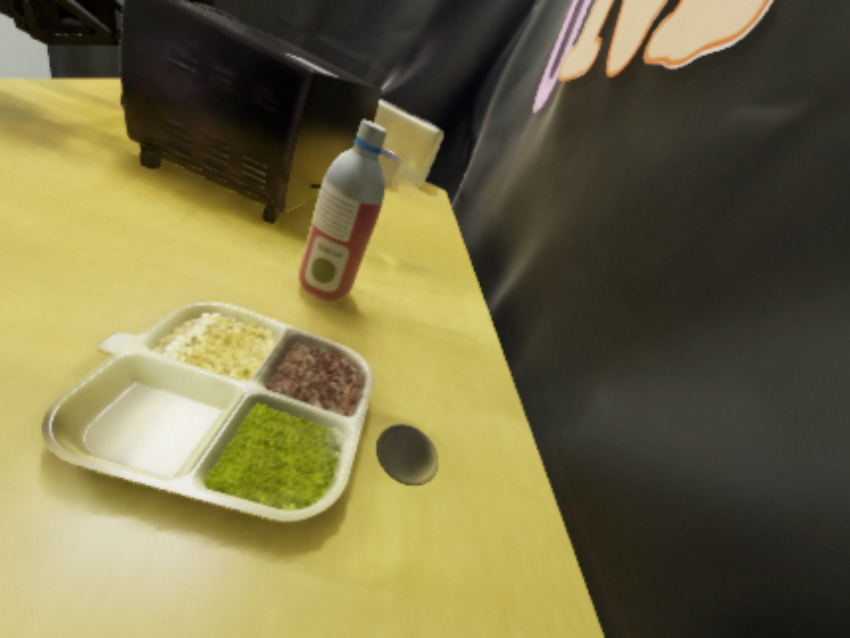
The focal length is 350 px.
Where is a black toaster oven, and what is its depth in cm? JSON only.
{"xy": [232, 88], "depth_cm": 42.6}
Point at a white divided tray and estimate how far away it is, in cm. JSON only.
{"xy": [240, 387], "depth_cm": 25.7}
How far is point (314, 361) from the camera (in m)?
0.32
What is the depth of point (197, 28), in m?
0.41
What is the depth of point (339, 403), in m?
0.29
